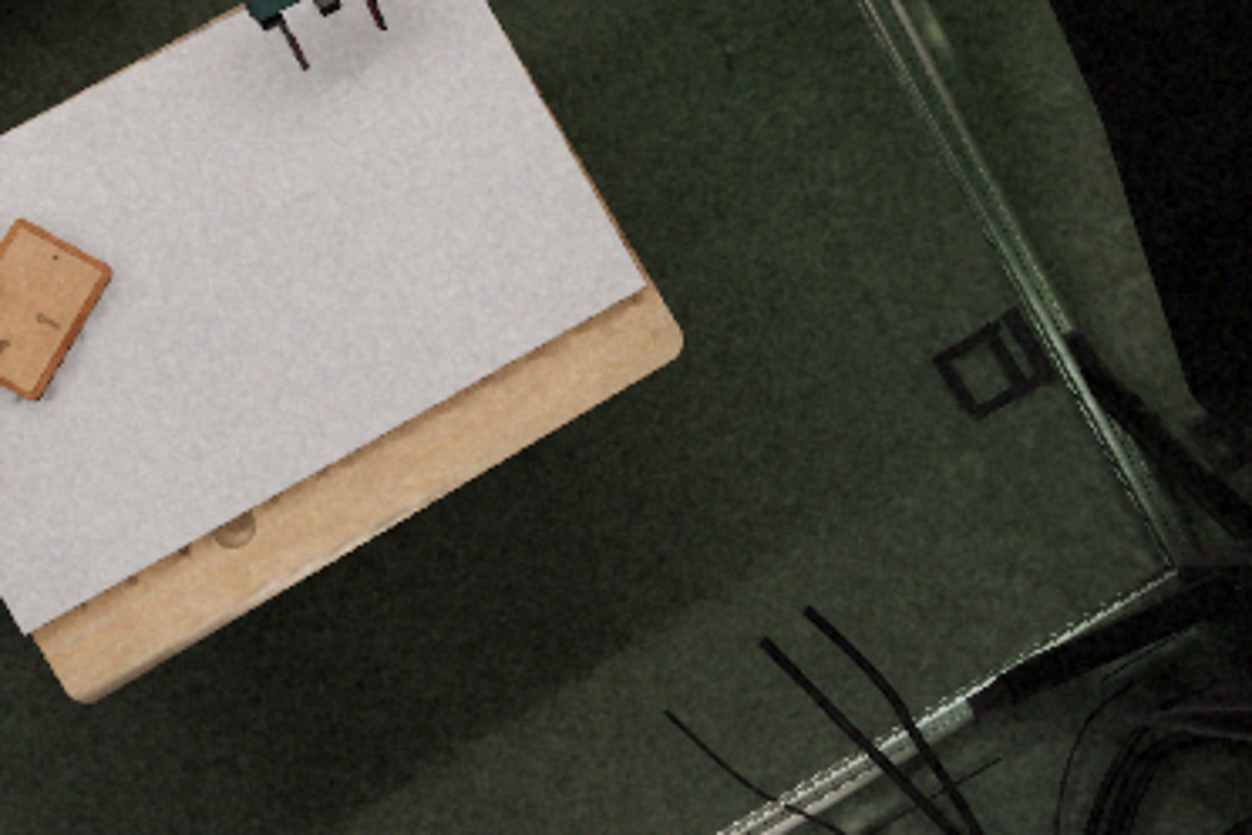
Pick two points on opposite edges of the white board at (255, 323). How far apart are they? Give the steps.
Actual span ≈ 49.7 cm
Opposite edges: (117, 76), (332, 460)
Span in pixels = √((332 − 117)² + (460 − 76)²) = 440 px
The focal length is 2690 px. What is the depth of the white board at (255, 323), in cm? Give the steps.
Depth = focal length × actual span / span in pixels = 2690 × 49.7 / 440 = 303.8 cm
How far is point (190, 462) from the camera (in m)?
3.022
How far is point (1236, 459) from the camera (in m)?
3.844
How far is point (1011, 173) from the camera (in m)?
3.828
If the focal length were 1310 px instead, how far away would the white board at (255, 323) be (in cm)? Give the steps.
Depth = focal length × actual span / span in pixels = 1310 × 49.7 / 440 = 148.0 cm
